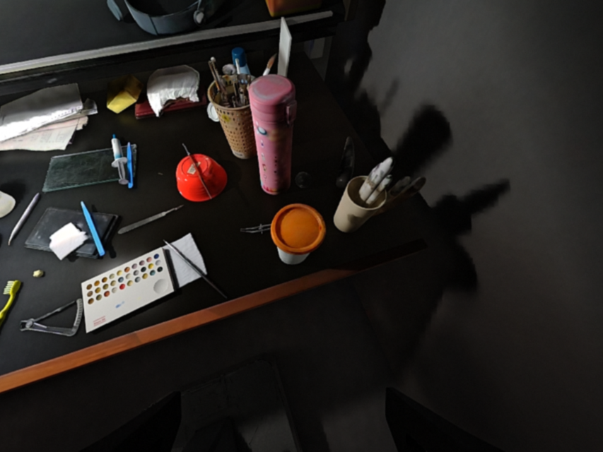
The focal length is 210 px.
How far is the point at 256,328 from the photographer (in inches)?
41.17

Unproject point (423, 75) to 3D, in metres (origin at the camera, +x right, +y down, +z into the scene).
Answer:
(0.246, -0.315, 0.475)

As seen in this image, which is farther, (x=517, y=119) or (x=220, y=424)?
(x=220, y=424)

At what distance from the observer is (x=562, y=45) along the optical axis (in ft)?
0.990

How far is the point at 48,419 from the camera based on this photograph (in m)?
0.799

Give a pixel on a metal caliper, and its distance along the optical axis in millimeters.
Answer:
(35,325), 314 millimeters

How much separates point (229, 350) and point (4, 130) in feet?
3.526

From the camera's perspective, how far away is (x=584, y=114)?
30.3 centimetres

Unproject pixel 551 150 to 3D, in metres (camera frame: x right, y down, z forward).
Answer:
(0.342, -0.107, 0.340)

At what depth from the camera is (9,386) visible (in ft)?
0.921

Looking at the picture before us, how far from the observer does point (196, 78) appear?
548 mm

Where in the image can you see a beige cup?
[363, 203]

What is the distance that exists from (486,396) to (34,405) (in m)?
1.711

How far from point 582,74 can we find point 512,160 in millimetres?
117

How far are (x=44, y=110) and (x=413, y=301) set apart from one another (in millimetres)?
1173

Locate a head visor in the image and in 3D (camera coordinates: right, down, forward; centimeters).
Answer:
[203,8], at (-18.9, -40.4, 37.3)

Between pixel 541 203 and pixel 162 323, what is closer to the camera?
pixel 162 323

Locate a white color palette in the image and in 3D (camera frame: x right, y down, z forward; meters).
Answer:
(141, 289), at (-0.297, 0.115, 0.350)

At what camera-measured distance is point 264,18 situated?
430 millimetres

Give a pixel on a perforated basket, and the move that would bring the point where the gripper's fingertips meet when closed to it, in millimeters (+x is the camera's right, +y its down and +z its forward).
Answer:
(242,140), offset (-126, -262, 351)

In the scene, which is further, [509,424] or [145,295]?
[509,424]

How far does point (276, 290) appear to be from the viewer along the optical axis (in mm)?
388
